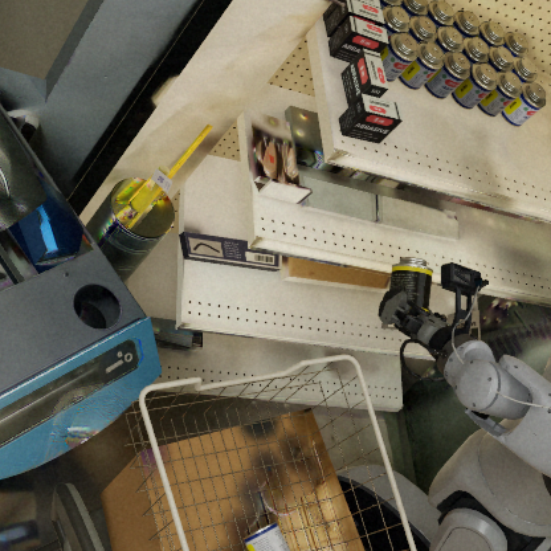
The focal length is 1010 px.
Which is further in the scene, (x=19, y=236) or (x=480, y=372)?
(x=19, y=236)

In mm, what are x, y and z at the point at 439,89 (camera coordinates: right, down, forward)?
(342, -389, 2094)

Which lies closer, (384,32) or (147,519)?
(147,519)

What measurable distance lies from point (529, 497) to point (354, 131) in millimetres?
768

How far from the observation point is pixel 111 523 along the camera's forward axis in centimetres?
201.6

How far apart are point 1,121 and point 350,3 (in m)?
0.71

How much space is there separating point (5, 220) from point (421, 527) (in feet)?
4.61

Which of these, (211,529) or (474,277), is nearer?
(474,277)

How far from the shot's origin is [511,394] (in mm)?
1433

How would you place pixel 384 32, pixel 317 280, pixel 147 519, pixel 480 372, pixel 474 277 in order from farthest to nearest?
pixel 317 280
pixel 384 32
pixel 147 519
pixel 474 277
pixel 480 372

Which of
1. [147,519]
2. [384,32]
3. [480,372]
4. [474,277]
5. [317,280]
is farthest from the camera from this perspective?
[317,280]

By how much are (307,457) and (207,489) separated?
0.772 ft

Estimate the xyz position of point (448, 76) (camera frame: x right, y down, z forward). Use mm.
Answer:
(357, -411, 2065)

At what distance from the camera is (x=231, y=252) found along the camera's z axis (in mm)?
2439

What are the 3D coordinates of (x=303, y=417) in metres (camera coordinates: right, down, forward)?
(0.057, 0.286, 2.039)

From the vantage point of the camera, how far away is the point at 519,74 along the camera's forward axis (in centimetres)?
218.5

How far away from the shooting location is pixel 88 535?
168.4 centimetres

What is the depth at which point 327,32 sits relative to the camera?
6.643ft

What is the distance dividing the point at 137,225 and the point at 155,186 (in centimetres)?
19.4

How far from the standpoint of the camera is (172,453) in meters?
1.86

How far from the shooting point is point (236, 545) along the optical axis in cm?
184.4

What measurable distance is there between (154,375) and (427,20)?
91.5 centimetres

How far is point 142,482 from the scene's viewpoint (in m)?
1.83
